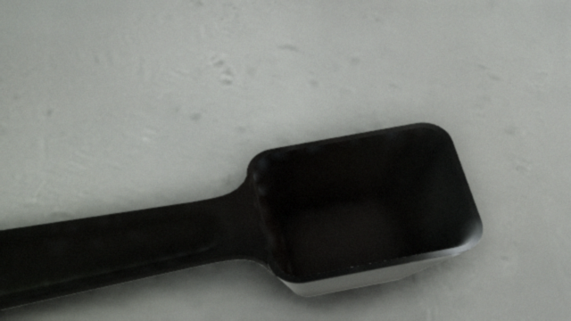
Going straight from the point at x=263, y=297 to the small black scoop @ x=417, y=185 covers 5.3 centimeters.
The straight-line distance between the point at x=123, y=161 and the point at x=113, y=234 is 3.6 centimeters.
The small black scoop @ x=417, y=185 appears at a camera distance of 36.9 centimeters.
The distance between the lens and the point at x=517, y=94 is 42.1 centimeters.
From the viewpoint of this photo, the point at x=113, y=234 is 35.1 centimeters away.
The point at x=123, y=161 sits 38.2 centimeters from the camera.
